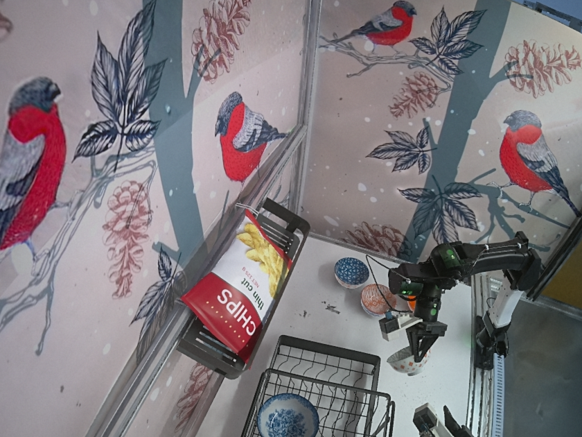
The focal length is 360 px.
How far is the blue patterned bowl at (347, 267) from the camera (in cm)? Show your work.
Actual span ≈ 11.1 cm
Edge pixels: (335, 272), (369, 272)
Span in pixels = 369 − 335 = 34 px
Distance = focal length × actual span / span in pixels = 360 × 11.1 / 34 = 117.5 cm
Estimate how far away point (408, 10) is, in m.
0.737
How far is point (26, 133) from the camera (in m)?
0.257
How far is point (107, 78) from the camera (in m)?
0.334
